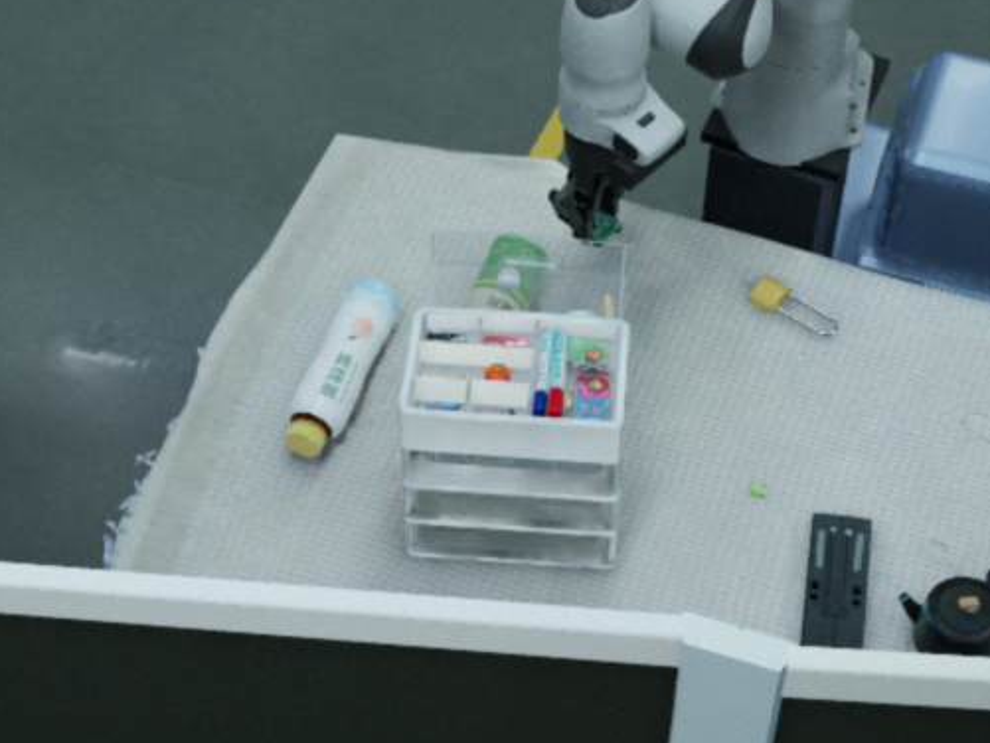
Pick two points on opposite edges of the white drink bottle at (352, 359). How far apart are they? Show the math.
Real span ≈ 5.4 cm
Opposite edges: (324, 346), (369, 368)
Apparent span = √((369 − 324)² + (368 − 346)²) = 50 px
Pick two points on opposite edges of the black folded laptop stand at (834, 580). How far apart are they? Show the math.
Real span ≈ 6.1 cm
Opposite edges: (806, 579), (867, 583)
Apparent span = √((867 − 806)² + (583 − 579)²) = 61 px
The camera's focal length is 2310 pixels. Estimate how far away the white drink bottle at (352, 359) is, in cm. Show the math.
Depth = focal length × real span / apparent span = 2310 × 5.4 / 50 = 249.5 cm
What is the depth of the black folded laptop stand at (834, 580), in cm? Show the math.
Depth = focal length × real span / apparent span = 2310 × 6.1 / 61 = 231.0 cm
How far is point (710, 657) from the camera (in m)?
1.125
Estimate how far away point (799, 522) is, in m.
2.393
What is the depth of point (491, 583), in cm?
235.2
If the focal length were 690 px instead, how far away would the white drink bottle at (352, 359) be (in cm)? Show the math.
Depth = focal length × real span / apparent span = 690 × 5.4 / 50 = 74.5 cm
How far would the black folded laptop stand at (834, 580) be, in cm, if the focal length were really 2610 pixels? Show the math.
Depth = focal length × real span / apparent span = 2610 × 6.1 / 61 = 261.0 cm
